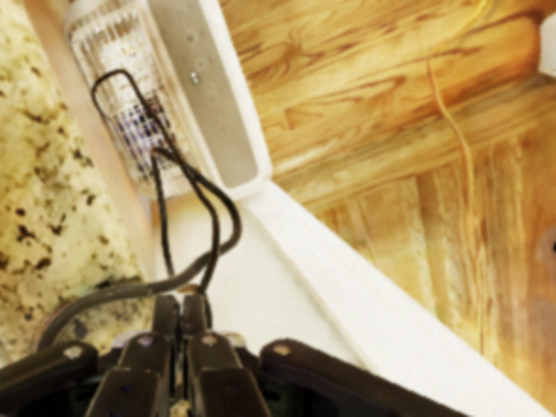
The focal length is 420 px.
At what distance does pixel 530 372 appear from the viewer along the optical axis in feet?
5.79

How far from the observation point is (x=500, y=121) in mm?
1383

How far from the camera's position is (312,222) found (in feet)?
1.95

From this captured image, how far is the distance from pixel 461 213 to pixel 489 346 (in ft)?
1.82

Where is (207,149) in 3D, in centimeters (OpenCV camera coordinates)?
(-11.6, -9.1, 66.7)

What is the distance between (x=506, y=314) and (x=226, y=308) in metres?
1.44

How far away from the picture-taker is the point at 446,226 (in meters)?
1.44

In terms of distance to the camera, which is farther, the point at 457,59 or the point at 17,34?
the point at 457,59

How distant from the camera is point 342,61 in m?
1.19

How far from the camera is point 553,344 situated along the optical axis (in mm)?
1744

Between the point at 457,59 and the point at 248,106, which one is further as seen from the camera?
the point at 457,59

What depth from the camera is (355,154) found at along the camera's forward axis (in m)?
1.28

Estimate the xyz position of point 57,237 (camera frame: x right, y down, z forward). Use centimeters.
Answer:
(-11.8, 1.5, 20.7)

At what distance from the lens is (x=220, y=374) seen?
0.08 meters

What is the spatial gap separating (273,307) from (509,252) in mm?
1304

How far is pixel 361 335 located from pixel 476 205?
3.943 ft

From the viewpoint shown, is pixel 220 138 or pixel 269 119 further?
pixel 269 119
